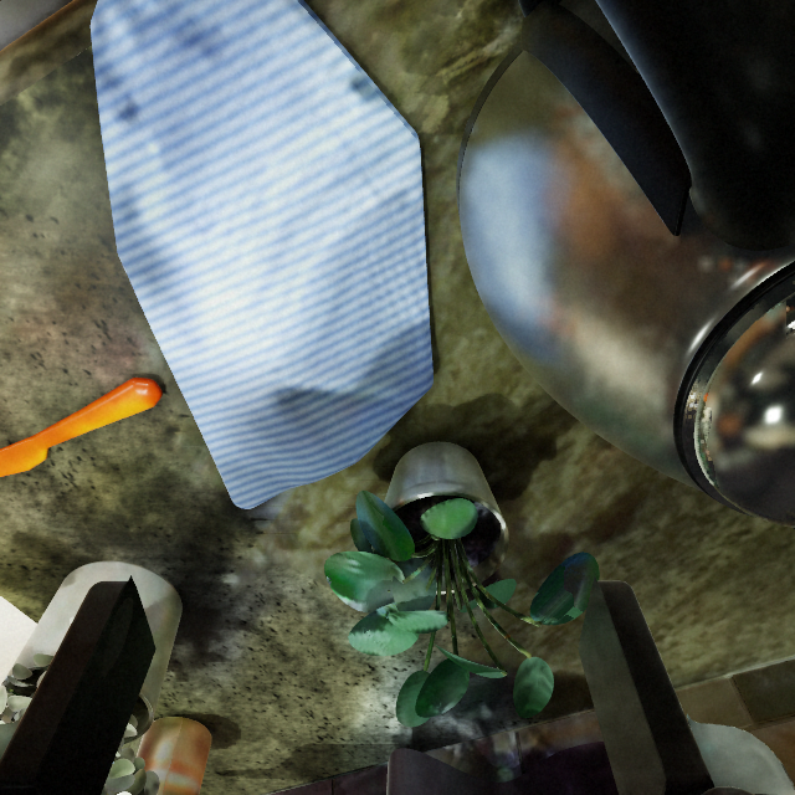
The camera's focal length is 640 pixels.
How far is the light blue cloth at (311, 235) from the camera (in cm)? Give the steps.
Real span ≈ 15.8 cm
Opposite edges: (120, 261), (424, 221)
Span in the image = sqrt((424 - 120)^2 + (261 - 221)^2) = 307 px
Distance from the camera = focal length * real span / span in the image = 640 * 15.8 / 307 = 32.9 cm
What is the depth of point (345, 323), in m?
0.348
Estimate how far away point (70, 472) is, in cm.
42.9
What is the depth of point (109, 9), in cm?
27.1
